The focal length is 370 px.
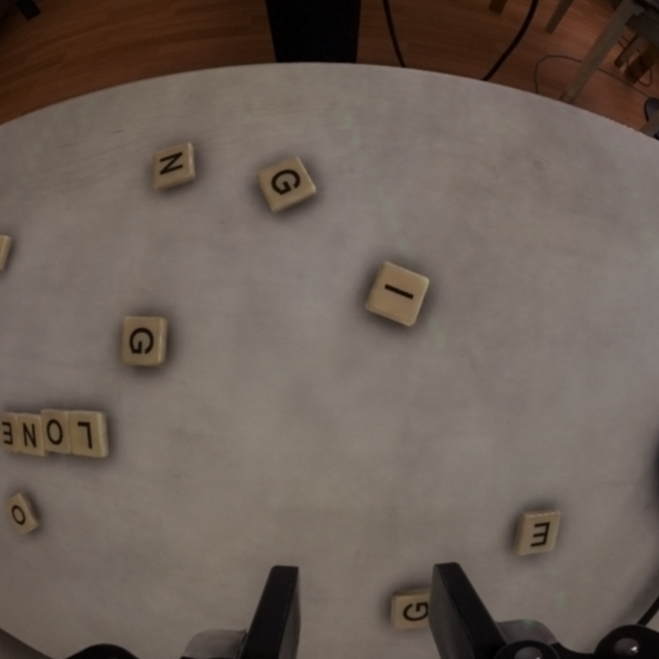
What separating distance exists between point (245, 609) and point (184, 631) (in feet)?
0.124

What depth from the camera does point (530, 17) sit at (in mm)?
306

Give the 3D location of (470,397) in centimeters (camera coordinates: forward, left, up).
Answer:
(13.4, -5.4, -2.6)

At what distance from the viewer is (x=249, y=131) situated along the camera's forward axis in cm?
14.9

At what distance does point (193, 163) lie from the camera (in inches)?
5.72

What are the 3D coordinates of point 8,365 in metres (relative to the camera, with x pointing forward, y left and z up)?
(0.139, 0.167, -0.017)

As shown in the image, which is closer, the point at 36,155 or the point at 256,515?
the point at 256,515

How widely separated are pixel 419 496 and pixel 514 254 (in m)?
0.107

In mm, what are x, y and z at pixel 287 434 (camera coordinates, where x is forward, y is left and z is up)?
(134, 16, -39)

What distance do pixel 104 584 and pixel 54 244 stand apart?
6.69 inches

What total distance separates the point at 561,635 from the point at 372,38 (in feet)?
4.185

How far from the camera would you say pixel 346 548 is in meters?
0.128

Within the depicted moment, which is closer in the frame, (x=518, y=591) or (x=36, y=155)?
(x=518, y=591)

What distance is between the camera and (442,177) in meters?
0.144

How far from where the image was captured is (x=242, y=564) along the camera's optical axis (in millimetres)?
127

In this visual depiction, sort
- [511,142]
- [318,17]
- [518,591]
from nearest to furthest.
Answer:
[518,591] < [511,142] < [318,17]

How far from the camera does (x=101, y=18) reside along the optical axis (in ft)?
3.043

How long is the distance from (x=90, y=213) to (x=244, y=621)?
202 mm

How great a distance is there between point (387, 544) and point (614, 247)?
0.174 meters

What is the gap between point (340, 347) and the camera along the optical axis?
5.39 inches

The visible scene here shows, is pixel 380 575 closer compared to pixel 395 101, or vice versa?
pixel 380 575

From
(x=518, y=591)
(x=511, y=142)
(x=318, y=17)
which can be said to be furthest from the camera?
(x=318, y=17)

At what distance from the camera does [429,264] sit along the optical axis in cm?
14.0
